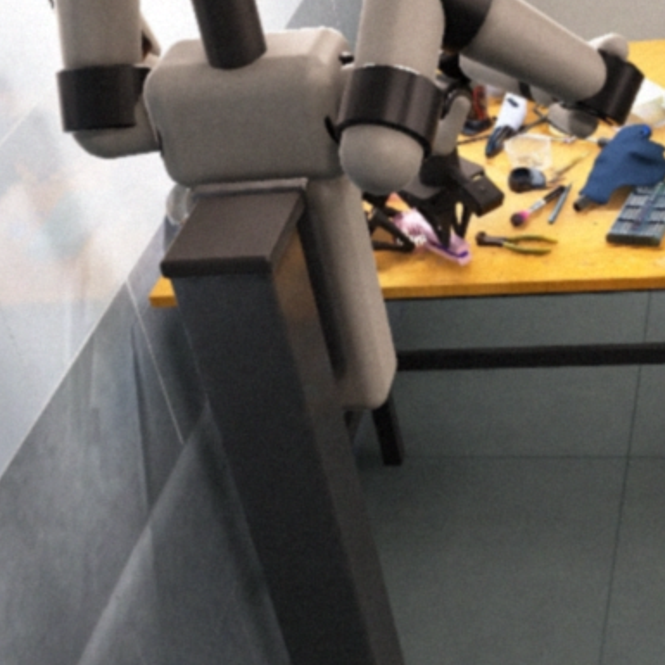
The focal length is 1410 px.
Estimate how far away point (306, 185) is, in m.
1.379
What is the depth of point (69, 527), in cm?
178.1
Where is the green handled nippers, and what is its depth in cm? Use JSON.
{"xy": [501, 242], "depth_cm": 191.0}
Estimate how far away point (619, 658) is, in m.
2.452
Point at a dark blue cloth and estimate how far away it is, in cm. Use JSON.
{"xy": [641, 152], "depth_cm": 196.1}
